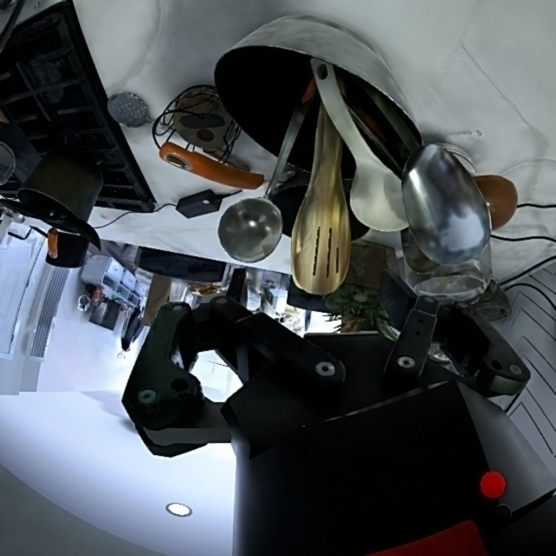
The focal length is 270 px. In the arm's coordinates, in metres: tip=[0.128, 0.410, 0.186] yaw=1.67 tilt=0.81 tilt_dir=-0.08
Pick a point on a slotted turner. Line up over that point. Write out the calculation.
Slotted turner: at (322, 211)
Where the gripper would land: (330, 118)
Offset right in the picture ≈ 0.008 m (as if seen from straight overhead; perspective puts the point's pixel left of the landing spot)
Offset up in the picture ≈ -0.050 m
Picture right, in the arm's axes = (cos(yaw), sin(yaw)) = (cos(1.67), sin(1.67)) = (-0.099, 0.995)
Picture up, in the arm's axes = (-sin(yaw), cos(yaw)) = (-0.995, -0.099)
Move = offset right * picture right + offset up * picture up = 0.008 * (-0.099, 0.995) + (-0.050) * (-0.995, -0.099) = (0.049, 0.013) m
New position = tip + move = (0.128, 0.410) + (0.049, 0.013) = (0.177, 0.423) m
Length of the move = sqrt(0.049^2 + 0.013^2) = 0.051 m
Lined up already (within 0.02 m)? 0.051 >= 0.02, so no
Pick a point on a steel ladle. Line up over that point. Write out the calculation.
Steel ladle: at (241, 235)
Where the gripper would land: (330, 118)
Offset right in the picture ≈ -0.071 m
Offset up in the picture ≈ -0.105 m
Picture right, in the arm's axes = (cos(yaw), sin(yaw)) = (cos(1.67), sin(1.67)) = (-0.099, 0.995)
Picture up, in the arm's axes = (-sin(yaw), cos(yaw)) = (-0.995, -0.099)
Move = offset right * picture right + offset up * picture up = -0.071 * (-0.099, 0.995) + (-0.105) * (-0.995, -0.099) = (0.112, -0.060) m
New position = tip + move = (0.128, 0.410) + (0.112, -0.060) = (0.240, 0.350) m
Length of the move = sqrt(0.112^2 + (-0.060)^2) = 0.127 m
Lined up already (within 0.02 m)? 0.127 >= 0.02, so no
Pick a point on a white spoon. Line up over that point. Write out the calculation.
White spoon: at (373, 202)
Where the gripper would land: (330, 118)
Offset right in the picture ≈ 0.067 m
Offset up in the picture ≈ -0.069 m
Picture right, in the arm's axes = (cos(yaw), sin(yaw)) = (cos(1.67), sin(1.67)) = (-0.099, 0.995)
Picture up, in the arm's axes = (-sin(yaw), cos(yaw)) = (-0.995, -0.099)
Move = offset right * picture right + offset up * picture up = 0.067 * (-0.099, 0.995) + (-0.069) * (-0.995, -0.099) = (0.062, 0.073) m
New position = tip + move = (0.128, 0.410) + (0.062, 0.073) = (0.190, 0.483) m
Length of the move = sqrt(0.062^2 + 0.073^2) = 0.096 m
Lined up already (within 0.02 m)? 0.096 >= 0.02, so no
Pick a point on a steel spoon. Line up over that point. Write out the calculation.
Steel spoon: at (430, 194)
Where the gripper would land: (330, 118)
Offset right in the picture ≈ 0.091 m
Offset up in the picture ≈ 0.007 m (as if seen from straight overhead; perspective puts the point's pixel below the landing spot)
Picture right, in the arm's axes = (cos(yaw), sin(yaw)) = (cos(1.67), sin(1.67)) = (-0.099, 0.995)
Picture up, in the arm's axes = (-sin(yaw), cos(yaw)) = (-0.995, -0.099)
Move = offset right * picture right + offset up * picture up = 0.091 * (-0.099, 0.995) + 0.007 * (-0.995, -0.099) = (-0.016, 0.090) m
New position = tip + move = (0.128, 0.410) + (-0.016, 0.090) = (0.112, 0.500) m
Length of the move = sqrt((-0.016)^2 + 0.090^2) = 0.091 m
Lined up already (within 0.02 m)? 0.091 >= 0.02, so no
